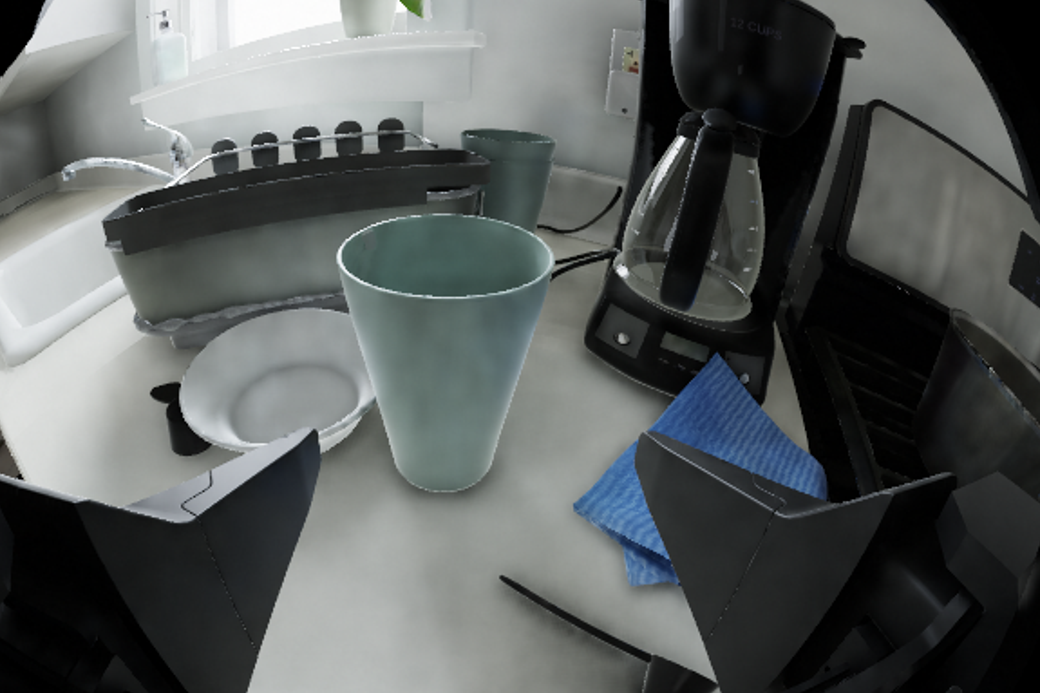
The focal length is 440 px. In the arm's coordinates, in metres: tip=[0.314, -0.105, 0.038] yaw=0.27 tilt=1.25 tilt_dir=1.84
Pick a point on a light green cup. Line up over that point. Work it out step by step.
Light green cup: pixel (476, 290)
Where the gripper would land: (464, 608)
Gap right in the picture ≈ 0.004 m
Gap up in the picture ≈ 0.128 m
Picture right, in the arm's axes = (cos(yaw), sin(yaw)) = (cos(0.27), sin(0.27)) = (0.964, 0.267)
Picture up, in the arm's axes = (-sin(yaw), cos(yaw)) = (-0.267, 0.964)
Move = gap right × picture right + gap up × picture up = 0.004 × (0.964, 0.267) + 0.128 × (-0.267, 0.964) = (-0.030, 0.124) m
Goal = tip + move = (0.314, -0.105) + (-0.030, 0.124) = (0.284, 0.019) m
Distance to move = √((-0.030)² + 0.124²) = 0.128 m
Lined up before moving (within 0.02 m)? 0.128 ≥ 0.02, so no
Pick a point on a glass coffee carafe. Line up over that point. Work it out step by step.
Glass coffee carafe: pixel (695, 265)
Where the gripper would land: (464, 608)
Gap right in the picture ≈ 0.136 m
Gap up in the picture ≈ 0.146 m
Picture right, in the arm's axes = (cos(yaw), sin(yaw)) = (cos(0.27), sin(0.27)) = (0.964, 0.267)
Picture up, in the arm's axes = (-sin(yaw), cos(yaw)) = (-0.267, 0.964)
Move = gap right × picture right + gap up × picture up = 0.136 × (0.964, 0.267) + 0.146 × (-0.267, 0.964) = (0.092, 0.177) m
Goal = tip + move = (0.314, -0.105) + (0.092, 0.177) = (0.406, 0.072) m
Distance to move = √(0.092² + 0.177²) = 0.199 m
Lined up before moving (within 0.02 m)? 0.199 ≥ 0.02, so no
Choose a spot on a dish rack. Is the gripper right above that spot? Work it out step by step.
Dish rack: pixel (384, 181)
Where the gripper would land: (464, 608)
Gap right in the picture ≈ -0.057 m
Gap up in the picture ≈ 0.222 m
Picture right, in the arm's axes = (cos(yaw), sin(yaw)) = (cos(0.27), sin(0.27)) = (0.964, 0.267)
Picture up, in the arm's axes = (-sin(yaw), cos(yaw)) = (-0.267, 0.964)
Move = gap right × picture right + gap up × picture up = -0.057 × (0.964, 0.267) + 0.222 × (-0.267, 0.964) = (-0.114, 0.199) m
Goal = tip + move = (0.314, -0.105) + (-0.114, 0.199) = (0.200, 0.094) m
Distance to move = √((-0.114)² + 0.199²) = 0.229 m
Lined up (within 0.02 m)? 0.229 ≥ 0.02, so no
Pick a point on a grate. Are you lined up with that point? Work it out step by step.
Grate: pixel (840, 362)
Where the gripper would land: (464, 608)
Gap right in the picture ≈ 0.348 m
Gap up in the picture ≈ 0.160 m
Picture right, in the arm's axes = (cos(yaw), sin(yaw)) = (cos(0.27), sin(0.27)) = (0.964, 0.267)
Picture up, in the arm's axes = (-sin(yaw), cos(yaw)) = (-0.267, 0.964)
Move = gap right × picture right + gap up × picture up = 0.348 × (0.964, 0.267) + 0.160 × (-0.267, 0.964) = (0.293, 0.247) m
Goal = tip + move = (0.314, -0.105) + (0.293, 0.247) = (0.607, 0.142) m
Distance to move = √(0.293² + 0.247²) = 0.383 m
Lined up (within 0.02 m)? 0.383 ≥ 0.02, so no
